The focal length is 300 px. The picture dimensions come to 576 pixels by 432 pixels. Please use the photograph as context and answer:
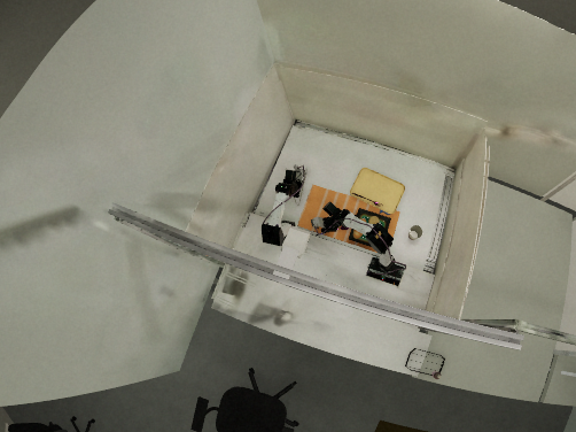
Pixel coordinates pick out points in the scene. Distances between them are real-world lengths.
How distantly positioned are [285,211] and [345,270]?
20.53 inches

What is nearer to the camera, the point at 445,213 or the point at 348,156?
the point at 445,213

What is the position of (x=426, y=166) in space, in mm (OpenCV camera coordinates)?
(908, -327, 1786)

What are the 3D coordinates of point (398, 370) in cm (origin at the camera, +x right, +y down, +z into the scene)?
(62.2, 87.0, 143.7)

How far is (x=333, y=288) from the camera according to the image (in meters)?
0.684

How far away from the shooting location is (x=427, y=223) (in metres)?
1.672

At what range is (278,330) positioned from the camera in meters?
1.630

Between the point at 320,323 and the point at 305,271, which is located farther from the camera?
the point at 305,271

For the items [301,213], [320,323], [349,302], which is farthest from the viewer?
[301,213]

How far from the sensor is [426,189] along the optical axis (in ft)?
5.707

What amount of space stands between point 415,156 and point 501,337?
1.476 meters

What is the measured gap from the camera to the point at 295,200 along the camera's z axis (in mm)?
1860

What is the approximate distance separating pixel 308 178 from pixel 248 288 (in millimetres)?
787

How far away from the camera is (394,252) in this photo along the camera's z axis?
5.439 ft

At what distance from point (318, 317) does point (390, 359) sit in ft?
1.592

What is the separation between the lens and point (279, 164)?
1.965m

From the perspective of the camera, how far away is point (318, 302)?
164.3 centimetres
